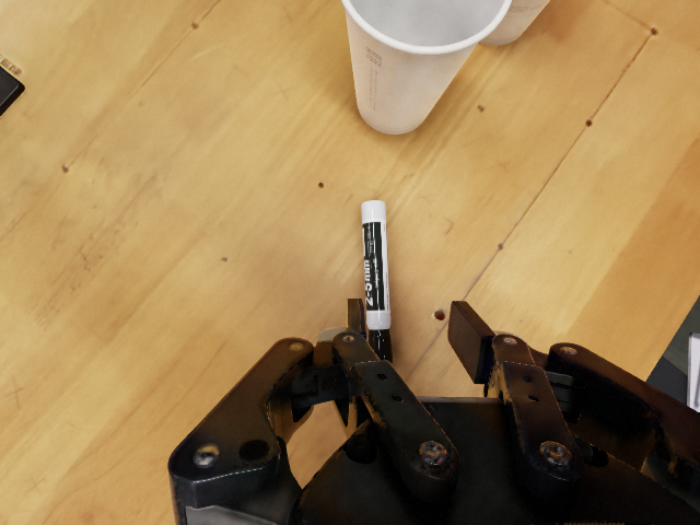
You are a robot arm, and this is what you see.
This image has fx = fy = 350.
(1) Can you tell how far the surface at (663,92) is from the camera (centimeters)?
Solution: 28.6 cm
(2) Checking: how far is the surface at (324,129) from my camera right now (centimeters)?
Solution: 27.7 cm
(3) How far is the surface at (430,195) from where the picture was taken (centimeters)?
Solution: 27.2 cm
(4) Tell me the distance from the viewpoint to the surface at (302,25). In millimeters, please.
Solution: 288 mm
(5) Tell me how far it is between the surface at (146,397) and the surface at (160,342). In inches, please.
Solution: 1.5 in
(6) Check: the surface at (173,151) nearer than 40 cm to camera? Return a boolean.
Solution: true
